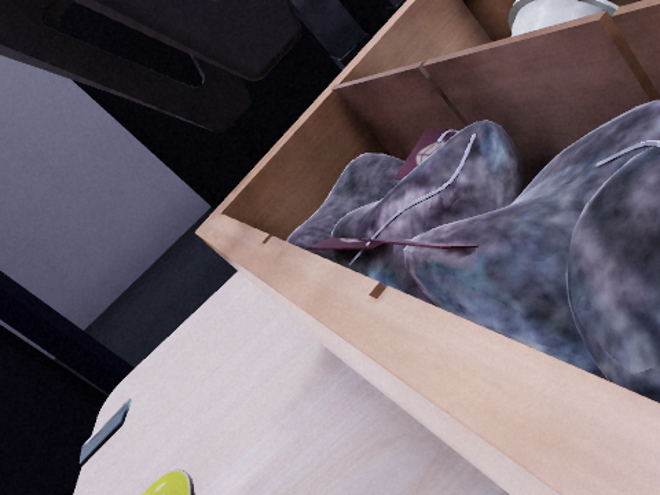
**For the spot at (583, 30) and the spot at (446, 391), how much farther from the camera is the first? A rough figure will do.**
By about 5 cm.

**For the spot at (193, 147) and the spot at (520, 293), how much farther from the camera is the first? A rough figure will do.**
By about 169 cm.

**For the spot at (219, 149) and the spot at (193, 22), how much farther from the camera is the first? A rough figure will do.**
By about 170 cm.

**What's the range from the camera to the spot at (294, 59)? A rough figure will do.**
It's about 173 cm away.

**how far is it the spot at (520, 293) to the spot at (219, 149)
A rough figure will do.**
The distance is about 177 cm.

**What is the Euclidean distance between the spot at (193, 22) and the spot at (294, 59)? A rough figure will do.**
170 cm or so.

